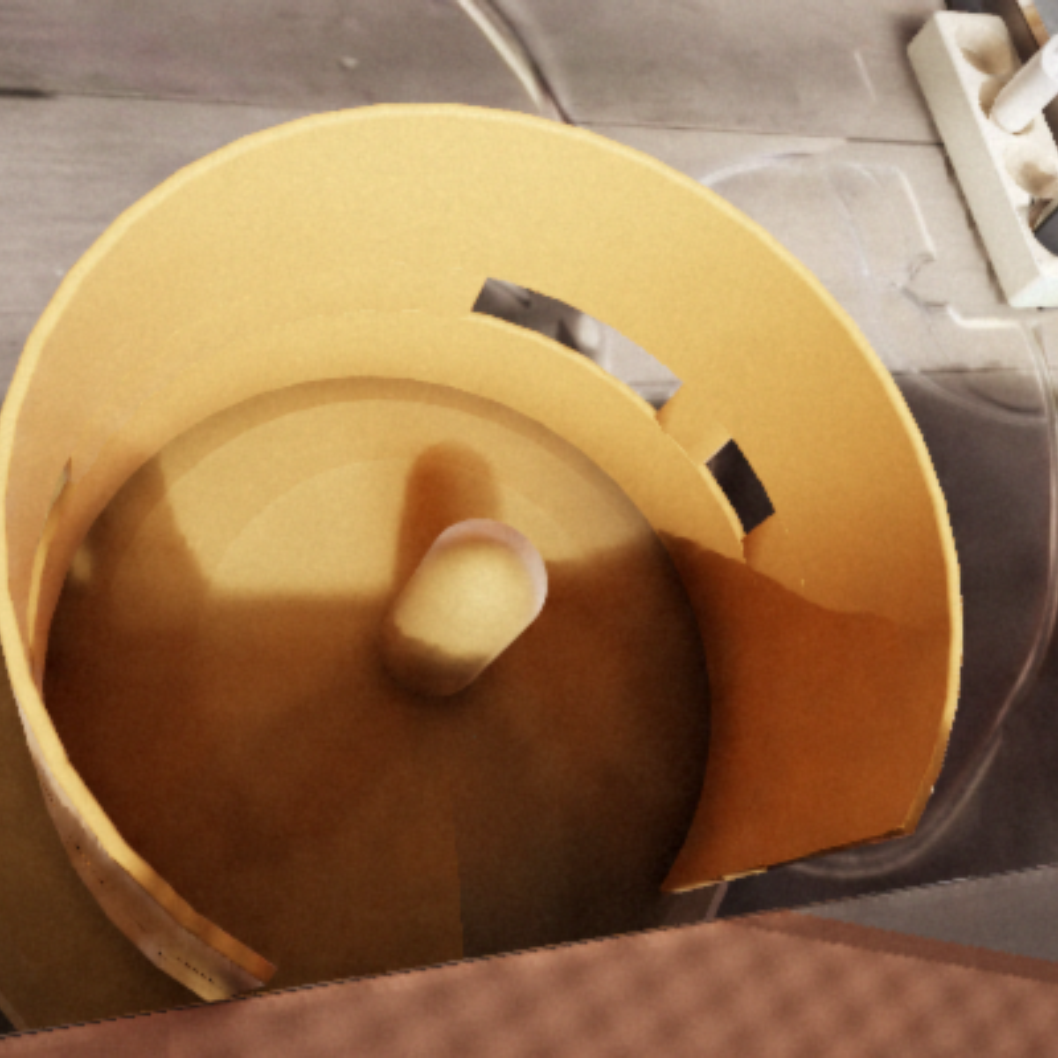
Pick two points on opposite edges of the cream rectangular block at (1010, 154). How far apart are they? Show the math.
Real span ~ 6.4 cm
Edges: (957, 176), (1052, 138)
Span in pixels = sqrt((1052 - 957)**2 + (176 - 138)**2) = 102 px
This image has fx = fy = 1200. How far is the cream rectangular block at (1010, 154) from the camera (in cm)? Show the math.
Depth = focal length * real span / span in pixels = 1200 * 6.4 / 102 = 75.3 cm
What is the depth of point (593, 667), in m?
0.334
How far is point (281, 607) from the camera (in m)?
0.308
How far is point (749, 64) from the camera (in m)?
0.762
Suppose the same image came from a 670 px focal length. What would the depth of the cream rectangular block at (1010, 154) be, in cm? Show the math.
Depth = focal length * real span / span in pixels = 670 * 6.4 / 102 = 42.0 cm
